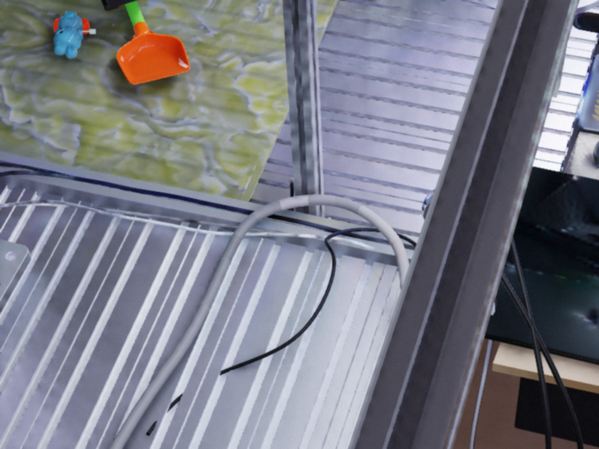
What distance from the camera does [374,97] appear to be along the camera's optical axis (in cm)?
216.1

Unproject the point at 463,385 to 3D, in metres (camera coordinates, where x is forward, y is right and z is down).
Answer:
(0.622, 0.069, 0.068)

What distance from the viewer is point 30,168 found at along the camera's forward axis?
77.99 inches

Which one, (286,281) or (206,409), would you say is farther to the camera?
(286,281)

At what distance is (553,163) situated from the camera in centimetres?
205.1

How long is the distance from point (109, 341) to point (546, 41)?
1.148 metres

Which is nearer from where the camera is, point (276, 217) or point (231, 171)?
point (276, 217)

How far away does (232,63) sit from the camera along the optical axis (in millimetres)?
2208

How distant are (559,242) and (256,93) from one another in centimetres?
51.2

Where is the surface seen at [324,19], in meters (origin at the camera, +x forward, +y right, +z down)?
(2.264, 0.039, -0.313)

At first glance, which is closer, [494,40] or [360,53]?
[494,40]

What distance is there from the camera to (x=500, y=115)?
0.731 metres

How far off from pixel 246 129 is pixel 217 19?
0.245 metres

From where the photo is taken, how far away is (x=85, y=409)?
5.738ft

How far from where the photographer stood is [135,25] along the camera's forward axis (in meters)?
2.226

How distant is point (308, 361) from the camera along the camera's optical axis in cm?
178.2

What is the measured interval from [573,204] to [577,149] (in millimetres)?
123
